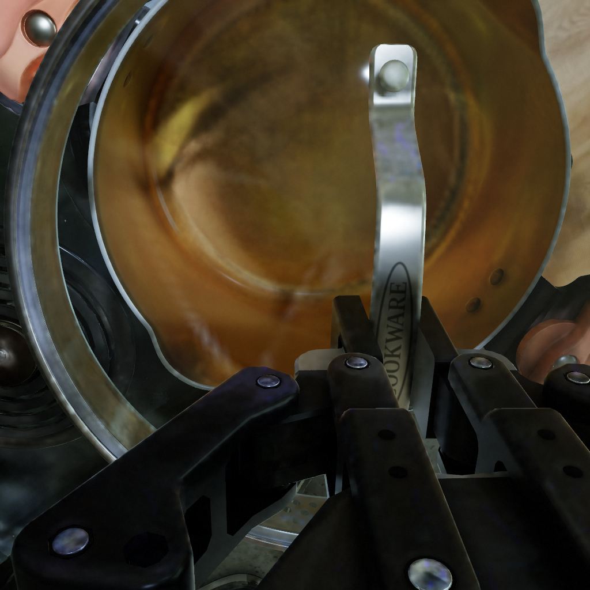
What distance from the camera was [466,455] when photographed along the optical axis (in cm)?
12.8

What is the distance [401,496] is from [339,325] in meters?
0.07

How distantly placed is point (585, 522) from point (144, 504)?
0.194ft

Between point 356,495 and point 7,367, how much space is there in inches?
17.16

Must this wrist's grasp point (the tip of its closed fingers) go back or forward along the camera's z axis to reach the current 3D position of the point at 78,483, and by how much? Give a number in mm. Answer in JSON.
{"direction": "forward", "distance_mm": 338}

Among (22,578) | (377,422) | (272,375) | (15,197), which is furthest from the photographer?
(15,197)

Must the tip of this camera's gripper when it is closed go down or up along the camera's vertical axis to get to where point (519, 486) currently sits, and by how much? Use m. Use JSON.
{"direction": "down", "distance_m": 0.019}

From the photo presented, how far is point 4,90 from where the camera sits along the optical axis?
245mm

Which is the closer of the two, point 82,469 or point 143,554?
point 143,554

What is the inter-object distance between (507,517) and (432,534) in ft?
0.06

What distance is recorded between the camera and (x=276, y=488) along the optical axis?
0.12 metres

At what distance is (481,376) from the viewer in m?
0.12

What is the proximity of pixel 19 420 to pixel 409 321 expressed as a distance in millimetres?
421

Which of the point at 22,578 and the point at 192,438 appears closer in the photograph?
the point at 22,578

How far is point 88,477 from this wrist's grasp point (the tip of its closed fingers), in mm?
413

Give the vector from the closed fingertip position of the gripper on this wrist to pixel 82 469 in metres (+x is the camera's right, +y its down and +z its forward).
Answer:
(-0.200, 0.136, 0.340)

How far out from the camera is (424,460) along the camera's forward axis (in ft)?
0.29

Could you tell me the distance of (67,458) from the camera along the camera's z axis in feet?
1.67

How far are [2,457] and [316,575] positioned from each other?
1.644 feet

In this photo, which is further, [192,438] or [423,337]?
[423,337]

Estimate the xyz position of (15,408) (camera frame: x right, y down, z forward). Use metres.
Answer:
(-0.216, 0.088, 0.475)

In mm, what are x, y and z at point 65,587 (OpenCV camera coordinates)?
(-28, 36, 75)

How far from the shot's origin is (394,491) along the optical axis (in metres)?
0.08

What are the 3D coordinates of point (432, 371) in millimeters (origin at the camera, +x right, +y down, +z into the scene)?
(30, 17, 134)

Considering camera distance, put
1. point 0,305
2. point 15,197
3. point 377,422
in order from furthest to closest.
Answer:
point 0,305, point 15,197, point 377,422

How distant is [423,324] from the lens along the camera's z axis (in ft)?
0.49

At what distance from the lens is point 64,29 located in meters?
0.17
